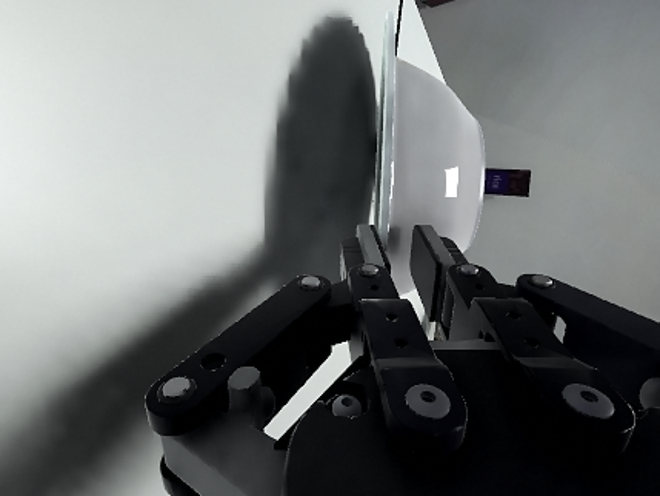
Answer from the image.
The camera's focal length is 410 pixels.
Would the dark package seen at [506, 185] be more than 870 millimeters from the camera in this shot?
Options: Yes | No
Yes
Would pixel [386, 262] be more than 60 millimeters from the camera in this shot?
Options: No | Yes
Yes
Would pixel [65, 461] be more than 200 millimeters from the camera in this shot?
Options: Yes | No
No
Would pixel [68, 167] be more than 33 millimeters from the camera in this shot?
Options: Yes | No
Yes
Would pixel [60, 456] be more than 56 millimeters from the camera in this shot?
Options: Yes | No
Yes
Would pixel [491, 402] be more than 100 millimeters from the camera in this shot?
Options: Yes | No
No
